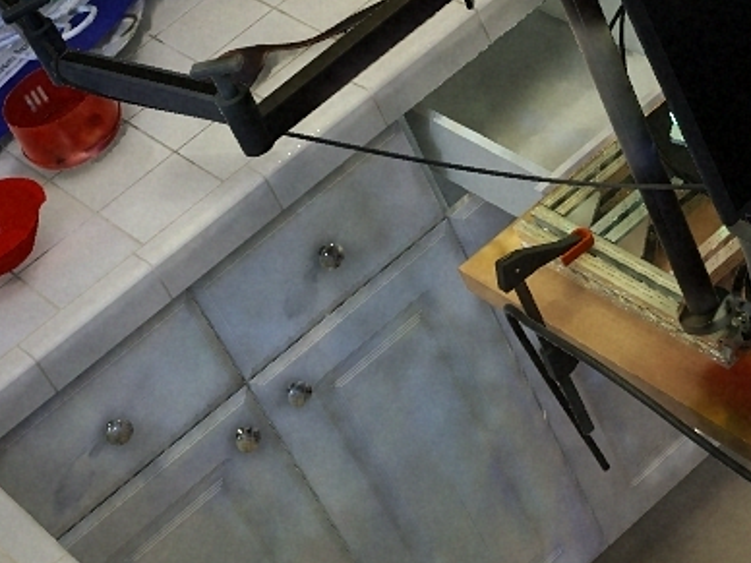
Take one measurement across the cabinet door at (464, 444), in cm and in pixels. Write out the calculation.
Actual span ≈ 30.8 cm
Edge pixels: (333, 525), (536, 400)
Apparent span = √((536 − 333)² + (525 − 400)²) = 238 px
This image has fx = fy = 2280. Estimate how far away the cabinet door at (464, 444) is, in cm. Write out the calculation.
Distance = focal length × actual span ÷ apparent span = 2280 × 30.8 ÷ 238 = 295.1 cm
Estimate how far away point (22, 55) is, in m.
2.638
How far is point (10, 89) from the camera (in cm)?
264.0
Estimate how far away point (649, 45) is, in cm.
169.9
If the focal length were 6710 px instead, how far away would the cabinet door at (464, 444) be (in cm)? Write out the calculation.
Distance = focal length × actual span ÷ apparent span = 6710 × 30.8 ÷ 238 = 868.4 cm
